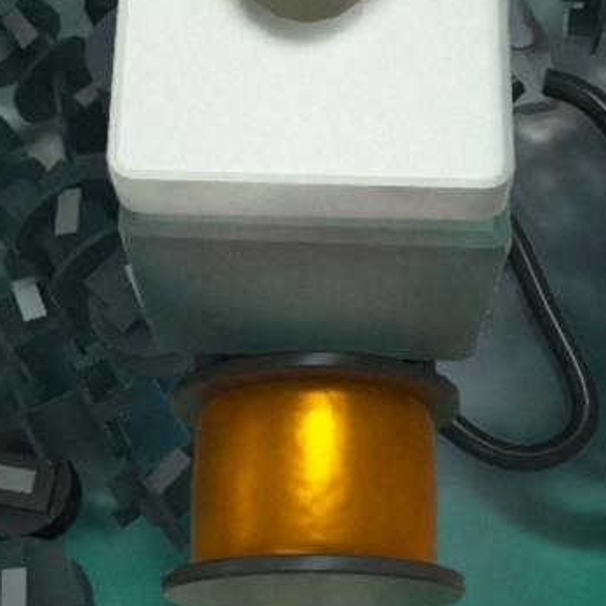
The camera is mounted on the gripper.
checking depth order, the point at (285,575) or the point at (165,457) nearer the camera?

The point at (285,575) is nearer.

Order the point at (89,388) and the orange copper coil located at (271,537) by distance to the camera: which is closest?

Pretty sure it's the orange copper coil located at (271,537).

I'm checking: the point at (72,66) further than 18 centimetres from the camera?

yes

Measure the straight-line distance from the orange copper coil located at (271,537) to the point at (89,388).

Somewhere around 24.2 centimetres.

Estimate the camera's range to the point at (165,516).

I'd say 33.2 centimetres.

